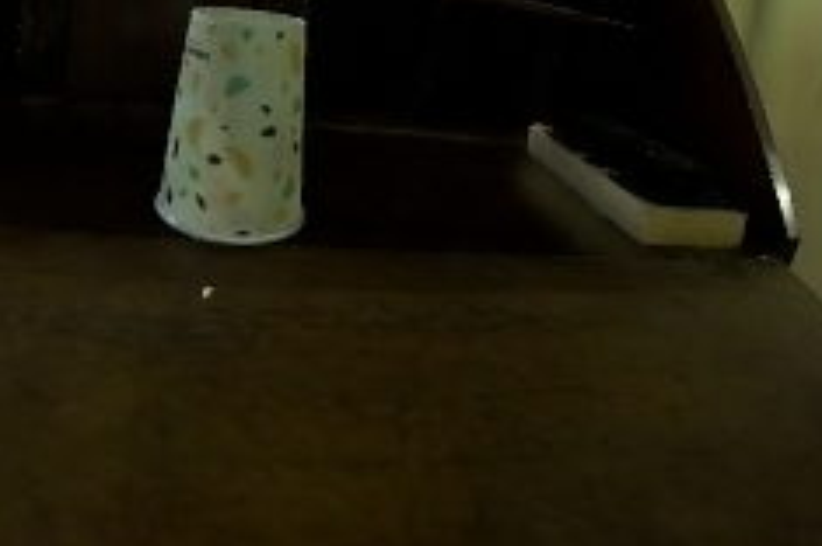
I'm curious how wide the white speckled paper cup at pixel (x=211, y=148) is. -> To fit around the white speckled paper cup at pixel (x=211, y=148), the fingers should spread 66 mm.
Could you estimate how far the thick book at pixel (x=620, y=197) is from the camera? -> The thick book at pixel (x=620, y=197) lies at roughly 432 mm from the camera.
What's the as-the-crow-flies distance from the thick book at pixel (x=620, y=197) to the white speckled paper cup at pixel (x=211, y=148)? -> The white speckled paper cup at pixel (x=211, y=148) lies at a distance from the thick book at pixel (x=620, y=197) of about 287 mm.
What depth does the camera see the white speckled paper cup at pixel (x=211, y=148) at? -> The white speckled paper cup at pixel (x=211, y=148) is at a depth of 303 mm.
